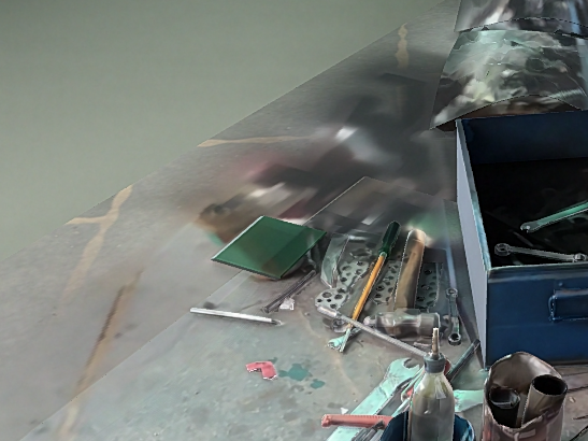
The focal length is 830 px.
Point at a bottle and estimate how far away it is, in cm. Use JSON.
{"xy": [439, 409], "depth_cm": 92.4}
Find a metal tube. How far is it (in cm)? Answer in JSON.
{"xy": [539, 401], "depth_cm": 93.5}
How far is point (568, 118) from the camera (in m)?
1.47
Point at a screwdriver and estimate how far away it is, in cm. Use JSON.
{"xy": [390, 242], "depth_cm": 144.5}
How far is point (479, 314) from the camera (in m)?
1.22
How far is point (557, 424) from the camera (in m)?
0.96
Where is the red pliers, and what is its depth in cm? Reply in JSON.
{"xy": [366, 423], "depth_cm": 107.7}
